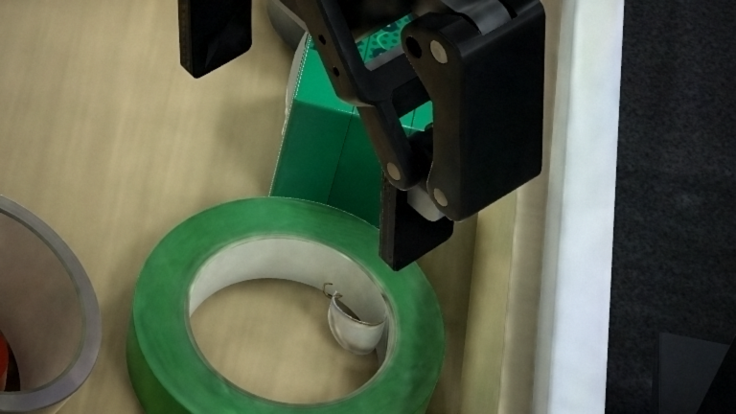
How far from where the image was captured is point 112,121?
881mm

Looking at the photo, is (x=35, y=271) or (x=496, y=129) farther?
(x=35, y=271)

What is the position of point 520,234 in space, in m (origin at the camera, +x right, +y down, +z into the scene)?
(0.055, 0.010, 0.775)

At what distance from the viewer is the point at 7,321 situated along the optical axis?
791 millimetres

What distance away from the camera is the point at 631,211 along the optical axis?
6.193 ft

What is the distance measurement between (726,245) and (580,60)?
3.633 ft

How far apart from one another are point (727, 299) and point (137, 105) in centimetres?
104.2

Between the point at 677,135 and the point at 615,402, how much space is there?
31.4 centimetres

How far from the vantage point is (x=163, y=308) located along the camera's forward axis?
79.3 centimetres

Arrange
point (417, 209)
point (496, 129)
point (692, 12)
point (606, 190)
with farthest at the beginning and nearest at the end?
point (692, 12) > point (606, 190) > point (417, 209) > point (496, 129)

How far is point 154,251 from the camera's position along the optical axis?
809 mm

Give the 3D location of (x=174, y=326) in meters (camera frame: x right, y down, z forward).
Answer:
(-0.071, 0.044, 0.788)

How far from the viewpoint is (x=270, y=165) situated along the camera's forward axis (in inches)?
34.73

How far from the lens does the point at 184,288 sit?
80.0 centimetres

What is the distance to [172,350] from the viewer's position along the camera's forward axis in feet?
2.564

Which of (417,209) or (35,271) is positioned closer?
(417,209)

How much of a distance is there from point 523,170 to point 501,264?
0.253 meters
